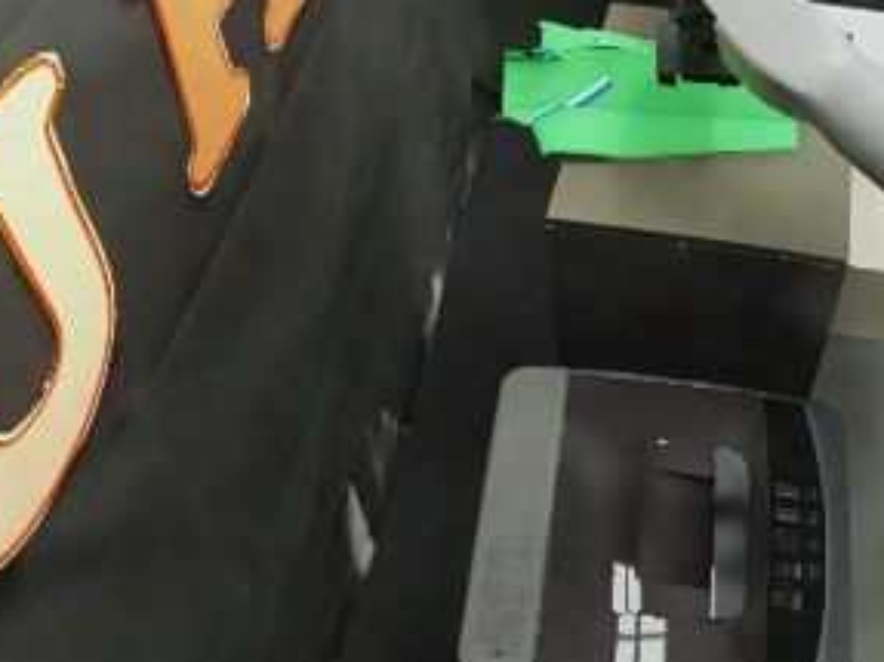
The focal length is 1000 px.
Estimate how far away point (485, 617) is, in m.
1.145
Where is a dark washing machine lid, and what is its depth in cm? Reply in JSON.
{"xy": [666, 595], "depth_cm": 115.7}
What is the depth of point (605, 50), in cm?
118.3
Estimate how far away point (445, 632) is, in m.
1.871
